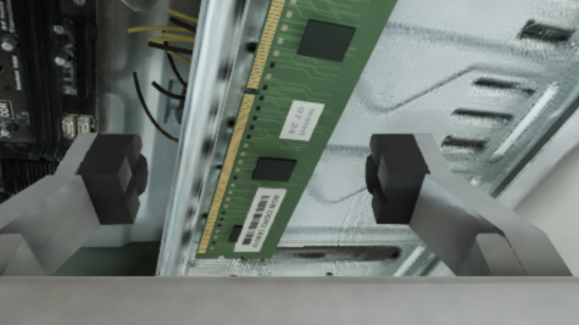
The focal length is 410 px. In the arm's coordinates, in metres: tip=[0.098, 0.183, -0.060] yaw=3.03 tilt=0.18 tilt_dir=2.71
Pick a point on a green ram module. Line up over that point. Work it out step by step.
Green ram module: pixel (299, 59)
Spot straight below the gripper: (253, 132)
Offset right in the picture ≈ 0.012 m
Offset up in the picture ≈ 0.024 m
Picture right, in the arm's axes = (cos(yaw), sin(yaw)) = (cos(3.03), sin(3.03)) = (-0.994, 0.111)
Picture up, in the arm's axes = (-sin(yaw), cos(yaw)) = (-0.111, -0.994)
Move = offset right * picture right + offset up * picture up = 0.012 * (-0.994, 0.111) + 0.024 * (-0.111, -0.994) = (-0.015, -0.023) m
Goal = tip + move = (0.098, 0.183) + (-0.015, -0.023) = (0.083, 0.160) m
Length of the move = sqrt((-0.015)^2 + (-0.023)^2) = 0.027 m
Lined up before the move (within 0.02 m)? 0.027 >= 0.02, so no
